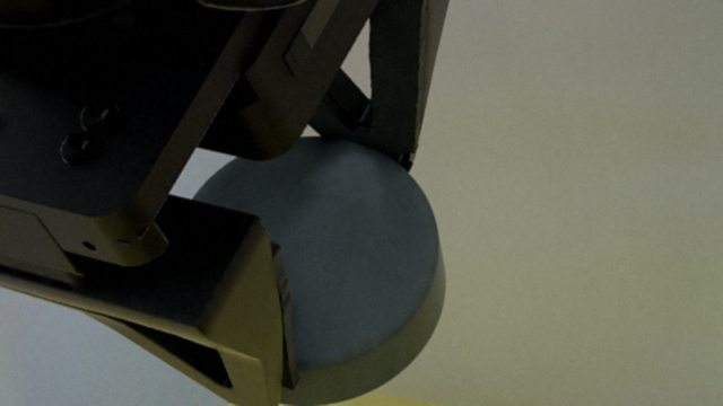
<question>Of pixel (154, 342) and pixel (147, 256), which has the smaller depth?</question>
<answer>Pixel (147, 256)</answer>
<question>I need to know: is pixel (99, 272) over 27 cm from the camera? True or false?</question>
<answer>True</answer>
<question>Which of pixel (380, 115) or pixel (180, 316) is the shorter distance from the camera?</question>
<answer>Pixel (180, 316)</answer>
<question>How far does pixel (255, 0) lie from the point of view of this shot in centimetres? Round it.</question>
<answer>About 35 cm</answer>
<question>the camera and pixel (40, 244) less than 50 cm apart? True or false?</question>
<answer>True</answer>
